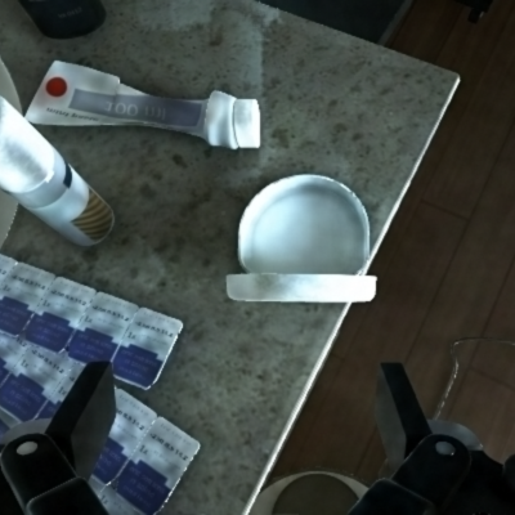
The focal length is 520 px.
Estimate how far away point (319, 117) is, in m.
0.36
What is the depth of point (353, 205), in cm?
32.8
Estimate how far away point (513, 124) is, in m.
1.31
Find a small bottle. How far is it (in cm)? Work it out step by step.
Location: (62, 192)
Endpoints: (44, 221), (85, 181)
Size in pixels = √((85 - 44)² + (221 - 181)²) = 57 px
Physical size ≈ 3.3 cm
Depth = focal length · physical size / size in pixels = 520 · 3.3 / 57 = 30.1 cm
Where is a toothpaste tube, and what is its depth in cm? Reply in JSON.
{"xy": [77, 94], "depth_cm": 36.9}
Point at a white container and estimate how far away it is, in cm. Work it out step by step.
Location: (291, 214)
Endpoints: (238, 238), (369, 238)
Size in pixels = 369 - 238 = 131 px
Physical size ≈ 8.1 cm
Depth = focal length · physical size / size in pixels = 520 · 8.1 / 131 = 32.2 cm
